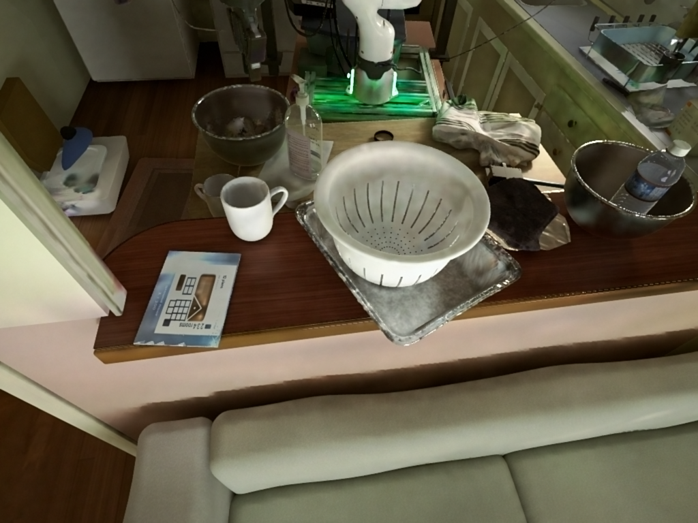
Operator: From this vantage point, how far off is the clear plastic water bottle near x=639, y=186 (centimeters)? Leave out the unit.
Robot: 68.9
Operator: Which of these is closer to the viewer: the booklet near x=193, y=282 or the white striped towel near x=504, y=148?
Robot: booklet
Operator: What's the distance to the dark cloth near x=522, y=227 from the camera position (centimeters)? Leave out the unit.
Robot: 75.8
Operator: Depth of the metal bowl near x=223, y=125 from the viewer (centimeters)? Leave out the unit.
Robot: 114.0
